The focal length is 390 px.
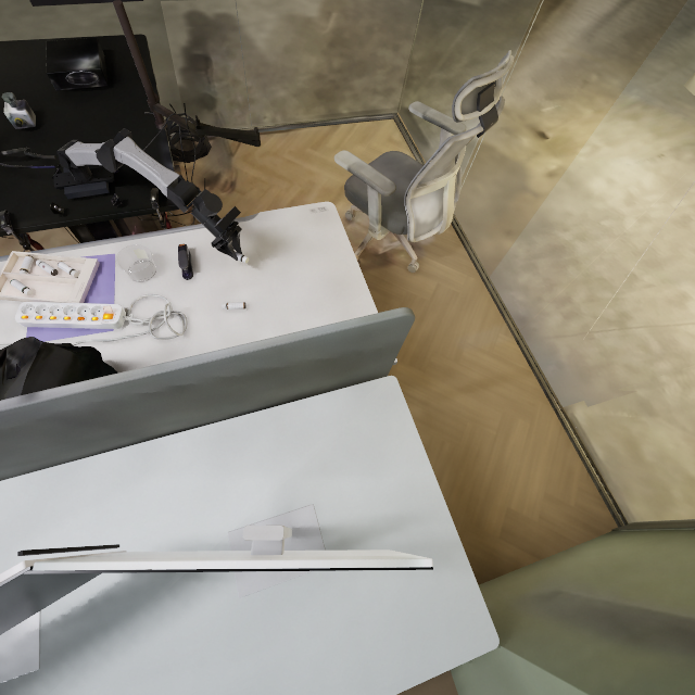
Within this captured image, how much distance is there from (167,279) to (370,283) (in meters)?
1.240

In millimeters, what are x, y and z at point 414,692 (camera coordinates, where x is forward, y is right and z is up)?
(1496, 258, -1334)

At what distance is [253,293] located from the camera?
138.0 centimetres

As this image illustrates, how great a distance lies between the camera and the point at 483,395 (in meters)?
2.073

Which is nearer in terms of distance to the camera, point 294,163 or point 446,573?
point 446,573

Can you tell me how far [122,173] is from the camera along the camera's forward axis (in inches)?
59.80

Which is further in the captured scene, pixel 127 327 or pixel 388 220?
pixel 388 220

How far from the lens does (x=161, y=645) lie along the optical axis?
0.924 m

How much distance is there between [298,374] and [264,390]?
0.366 feet

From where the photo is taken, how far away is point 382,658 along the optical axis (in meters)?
0.952

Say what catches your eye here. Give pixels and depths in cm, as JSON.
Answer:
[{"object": "clear plastic cup", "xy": [135, 257], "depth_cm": 137.5}, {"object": "light grey power cord", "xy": [154, 317], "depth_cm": 128.6}, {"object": "chair", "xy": [431, 192], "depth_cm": 191.1}, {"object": "white power strip", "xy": [39, 311], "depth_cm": 125.0}, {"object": "light wooden tray", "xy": [39, 280], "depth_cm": 131.9}]

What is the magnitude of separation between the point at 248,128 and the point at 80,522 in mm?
2727

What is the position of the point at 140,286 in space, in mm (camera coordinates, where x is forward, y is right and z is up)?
(1352, -723, 214)

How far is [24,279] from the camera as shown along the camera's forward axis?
1.318 m

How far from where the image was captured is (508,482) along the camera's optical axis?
6.176 feet

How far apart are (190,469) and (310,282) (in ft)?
2.415

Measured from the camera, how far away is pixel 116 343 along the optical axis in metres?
1.250
